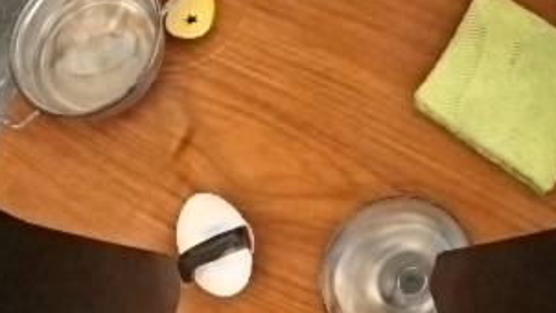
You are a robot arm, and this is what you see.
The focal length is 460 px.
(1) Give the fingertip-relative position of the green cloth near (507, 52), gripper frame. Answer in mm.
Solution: 135 millimeters right / 10 millimeters up / 177 millimeters forward
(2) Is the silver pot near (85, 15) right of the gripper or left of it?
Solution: left
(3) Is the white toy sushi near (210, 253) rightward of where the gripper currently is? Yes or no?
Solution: no
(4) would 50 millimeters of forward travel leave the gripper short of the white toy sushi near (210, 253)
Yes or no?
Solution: yes
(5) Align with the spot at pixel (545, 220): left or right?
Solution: right
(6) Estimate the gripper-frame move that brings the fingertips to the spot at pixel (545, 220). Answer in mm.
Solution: 156 millimeters right / 80 millimeters down / 123 millimeters forward
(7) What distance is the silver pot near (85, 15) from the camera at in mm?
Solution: around 275 millimeters
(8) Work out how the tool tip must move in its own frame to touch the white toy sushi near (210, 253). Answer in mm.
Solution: 40 millimeters left / 65 millimeters down / 86 millimeters forward
